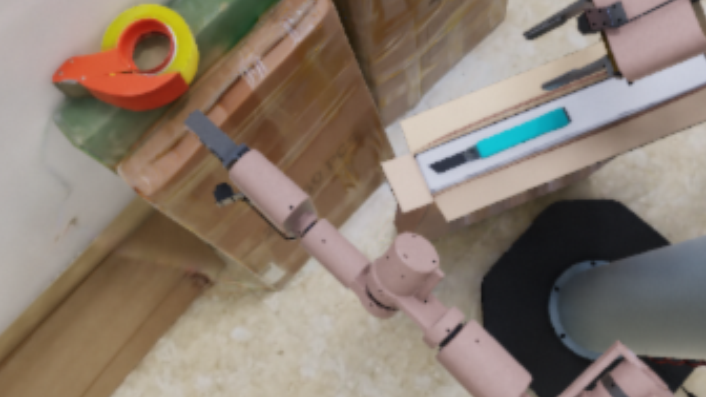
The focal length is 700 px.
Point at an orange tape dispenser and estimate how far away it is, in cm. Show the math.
Position in the image: (104, 68)
Edges: (100, 98), (186, 23)
Size in the image = √((186 - 100)² + (98 - 23)²) = 114 px
Actual size ≈ 15.9 cm
Distance from the camera = focal length × actual size / size in the image = 700 × 15.9 / 114 = 97.6 cm
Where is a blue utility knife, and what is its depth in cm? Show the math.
Position in the image: (499, 143)
Edges: (434, 170), (569, 114)
Size in the image = √((569 - 434)² + (170 - 114)²) = 146 px
Actual size ≈ 20.4 cm
Distance from the camera = focal length × actual size / size in the image = 700 × 20.4 / 146 = 97.8 cm
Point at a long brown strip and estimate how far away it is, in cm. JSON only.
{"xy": [49, 381], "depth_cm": 155.9}
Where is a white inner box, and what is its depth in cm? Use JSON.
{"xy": [614, 97], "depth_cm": 100.2}
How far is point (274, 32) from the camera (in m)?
1.06
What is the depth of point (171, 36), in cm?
97.2
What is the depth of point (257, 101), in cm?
107.6
